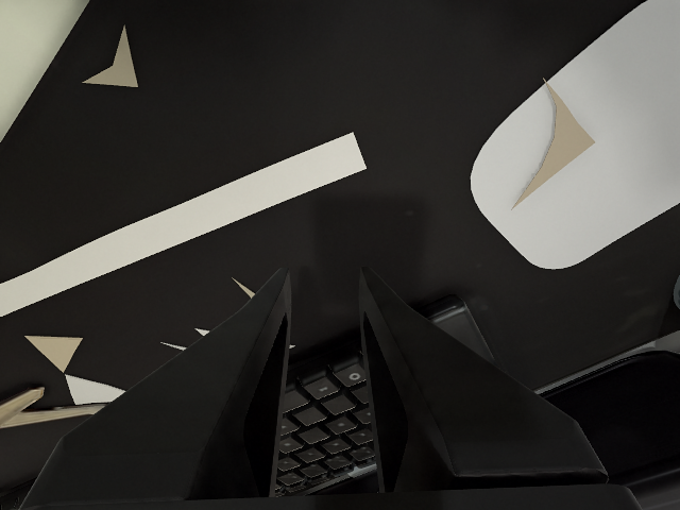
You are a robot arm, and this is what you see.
- teleop check: sideways distance from claw to the small beige paper scrap at (115, 75)? Use cm. Use signs: + is right.
= -6.0
- What's the forward offset of the long white paper strip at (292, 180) from the fingertips along the tool axis? Use cm.
= 2.9
- How far must the arm move sideways so the gripper is aligned with the triangular paper offcut at (61, 353)? Use cm. Use signs: + is right.
= -13.0
- Please report the distance between the fingertips and the paper scrap at (78, 385). Use cm.
= 16.3
